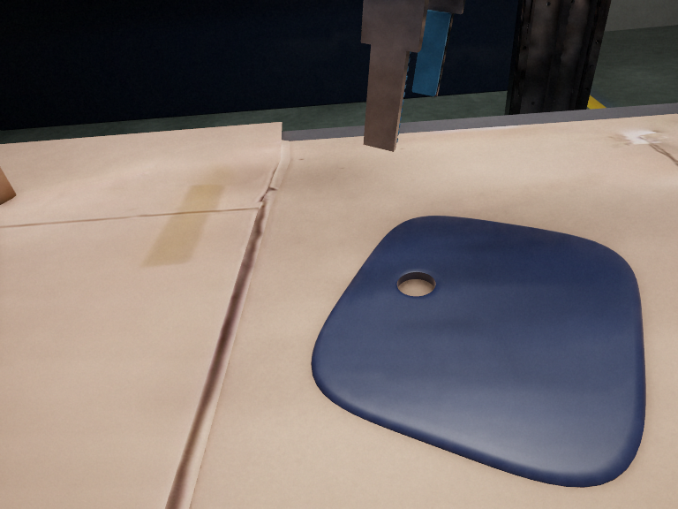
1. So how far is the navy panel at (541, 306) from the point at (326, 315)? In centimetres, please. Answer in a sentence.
A straight line from the navy panel at (541, 306) to the point at (326, 315) would be 15.7 centimetres long.
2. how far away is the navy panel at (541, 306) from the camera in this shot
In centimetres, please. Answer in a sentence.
The distance between the lens and the navy panel at (541, 306) is 31.8 centimetres.
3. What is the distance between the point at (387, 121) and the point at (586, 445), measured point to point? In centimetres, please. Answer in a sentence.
distance from the point at (387, 121) to the point at (586, 445) is roughly 20.0 centimetres
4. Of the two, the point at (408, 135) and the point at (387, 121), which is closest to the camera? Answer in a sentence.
The nearer to the camera, of the point at (408, 135) and the point at (387, 121), is the point at (387, 121).
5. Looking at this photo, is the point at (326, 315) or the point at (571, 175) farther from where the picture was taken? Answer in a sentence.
Seen from the camera, of the point at (326, 315) and the point at (571, 175) the further one is the point at (571, 175).
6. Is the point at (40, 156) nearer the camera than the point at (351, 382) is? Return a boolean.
False
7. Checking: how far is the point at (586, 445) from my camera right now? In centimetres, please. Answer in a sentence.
In this image, the depth of the point at (586, 445) is roughly 23.8 centimetres.
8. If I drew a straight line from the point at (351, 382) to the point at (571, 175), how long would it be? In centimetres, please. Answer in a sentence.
The actual distance between the point at (351, 382) and the point at (571, 175) is close to 36.0 centimetres.
